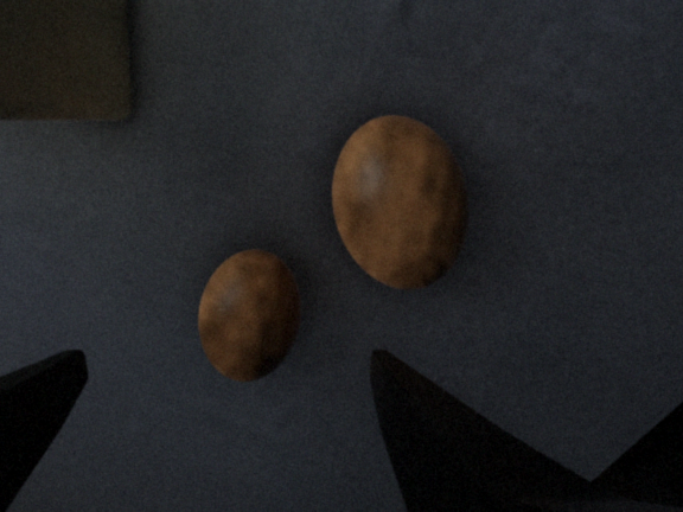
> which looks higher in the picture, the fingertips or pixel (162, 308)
pixel (162, 308)
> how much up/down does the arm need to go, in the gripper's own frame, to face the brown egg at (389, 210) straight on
4.6 centimetres up
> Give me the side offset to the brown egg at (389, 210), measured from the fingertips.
4.7 centimetres to the right
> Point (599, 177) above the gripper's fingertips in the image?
yes
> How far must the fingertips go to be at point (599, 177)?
14.3 centimetres
